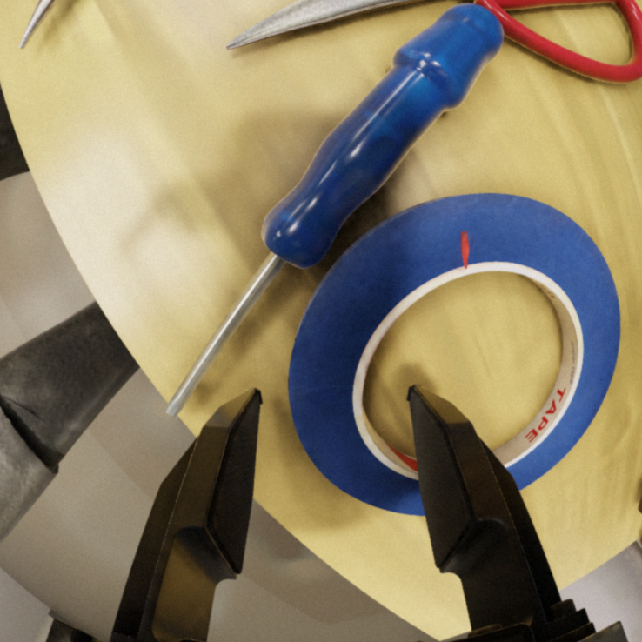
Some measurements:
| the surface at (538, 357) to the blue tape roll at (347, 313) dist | 7cm |
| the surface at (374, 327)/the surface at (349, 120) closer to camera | the surface at (349, 120) |
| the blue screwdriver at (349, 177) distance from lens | 7cm |
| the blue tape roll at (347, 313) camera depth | 9cm |
